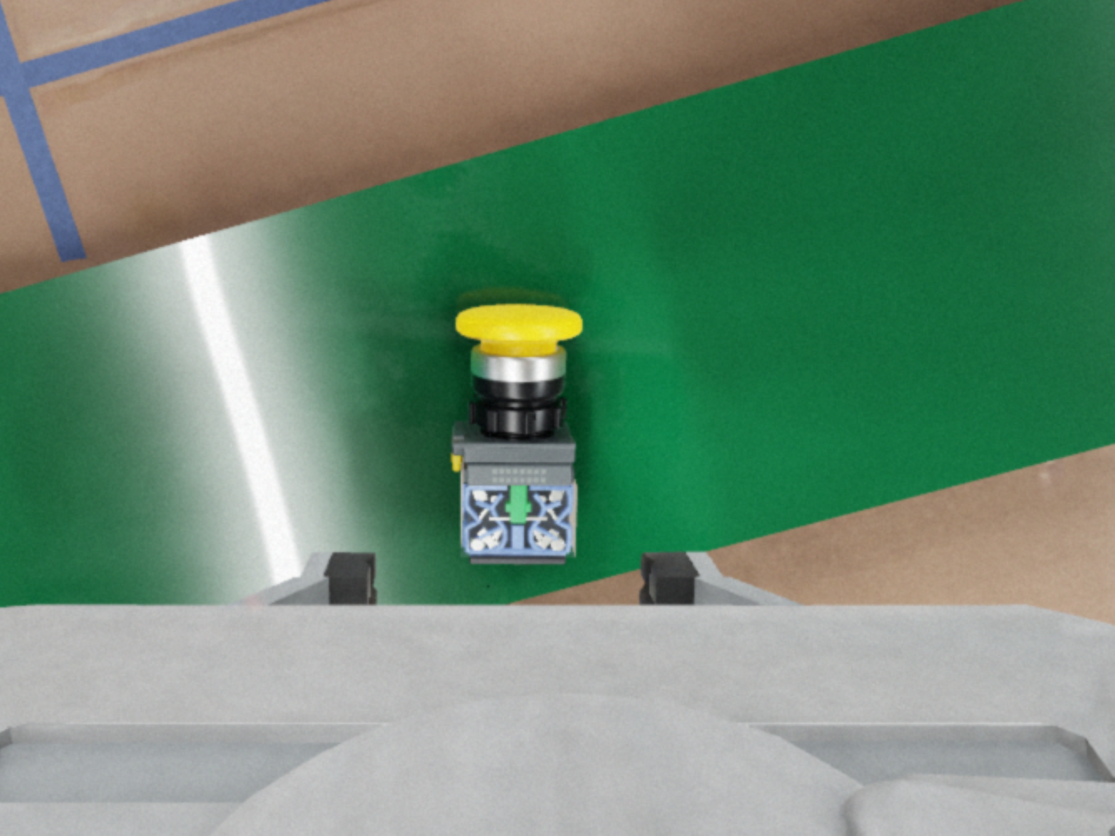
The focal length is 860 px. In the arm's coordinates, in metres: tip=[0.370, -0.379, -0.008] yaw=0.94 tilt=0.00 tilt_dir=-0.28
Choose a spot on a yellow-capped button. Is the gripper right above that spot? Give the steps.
Yellow-capped button: at (523, 436)
Where the gripper would land: (500, 497)
Error right in the image: about 0.008 m
Error up in the image: about 0.018 m
Image right, in the arm's axes = (cos(yaw), sin(yaw)) = (cos(0.94), sin(0.94)) = (0.590, 0.808)
Image up, in the arm's axes = (-sin(yaw), cos(yaw)) = (-0.808, 0.590)
Move = error right * image right + error up * image up = 0.008 * (0.590, 0.808) + 0.018 * (-0.808, 0.590) = (-0.010, 0.017) m
Goal = tip + move = (0.370, -0.379) + (-0.010, 0.017) = (0.360, -0.362) m
Distance to move = sqrt((-0.010)^2 + 0.017^2) = 0.01972 m
Lined up (within 0.02 m)? 0.01972 < 0.02, so yes
